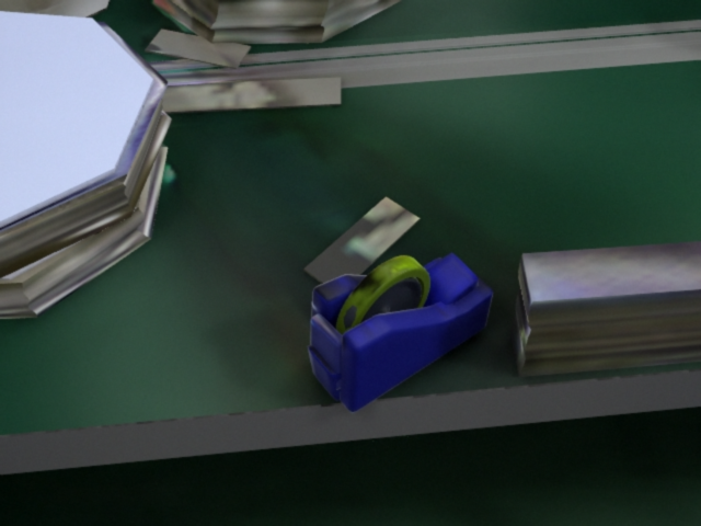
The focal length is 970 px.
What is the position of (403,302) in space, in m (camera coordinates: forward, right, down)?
(0.919, 0.050, 0.038)

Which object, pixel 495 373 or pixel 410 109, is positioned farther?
pixel 410 109

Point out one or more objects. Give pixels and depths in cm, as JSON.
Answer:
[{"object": "small cardboard scrap", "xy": [393, 220], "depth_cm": 108.2}, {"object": "blue tape dispenser", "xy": [406, 331], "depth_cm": 87.7}, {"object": "strip", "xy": [261, 95], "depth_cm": 122.7}]

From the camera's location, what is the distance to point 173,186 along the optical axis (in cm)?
112.6

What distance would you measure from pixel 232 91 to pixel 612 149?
475 millimetres

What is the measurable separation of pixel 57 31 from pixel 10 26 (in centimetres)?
5.7

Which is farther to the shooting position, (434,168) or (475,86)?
(475,86)

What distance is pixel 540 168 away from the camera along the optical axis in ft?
3.745

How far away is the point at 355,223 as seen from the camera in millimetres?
1085

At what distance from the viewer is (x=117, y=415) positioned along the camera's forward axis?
0.920 metres

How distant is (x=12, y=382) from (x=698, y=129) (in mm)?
836

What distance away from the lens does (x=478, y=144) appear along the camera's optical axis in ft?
3.840

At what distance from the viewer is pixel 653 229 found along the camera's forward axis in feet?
3.525

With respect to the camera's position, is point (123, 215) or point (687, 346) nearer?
point (687, 346)

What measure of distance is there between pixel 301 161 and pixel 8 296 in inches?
14.55

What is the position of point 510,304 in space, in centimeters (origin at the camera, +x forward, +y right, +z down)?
(100.6, 16.6, 4.2)

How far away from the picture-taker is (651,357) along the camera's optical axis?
943mm

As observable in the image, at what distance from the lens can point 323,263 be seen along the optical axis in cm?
104.1
